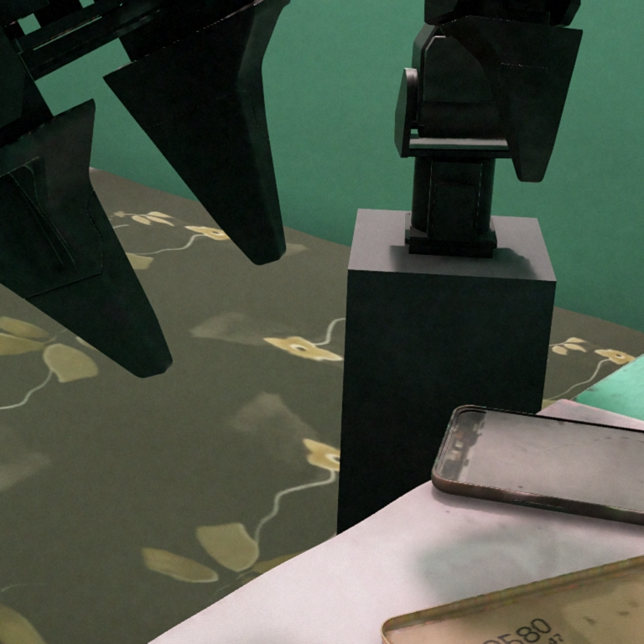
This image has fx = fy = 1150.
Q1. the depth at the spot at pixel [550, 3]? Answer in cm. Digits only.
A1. 52.7

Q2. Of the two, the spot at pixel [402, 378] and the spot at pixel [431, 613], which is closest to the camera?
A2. spot at pixel [431, 613]

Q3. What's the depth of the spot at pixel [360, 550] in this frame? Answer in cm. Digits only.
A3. 46.3

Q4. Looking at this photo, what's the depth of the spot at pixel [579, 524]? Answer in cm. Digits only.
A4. 48.5

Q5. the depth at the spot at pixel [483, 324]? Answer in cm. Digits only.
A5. 78.5

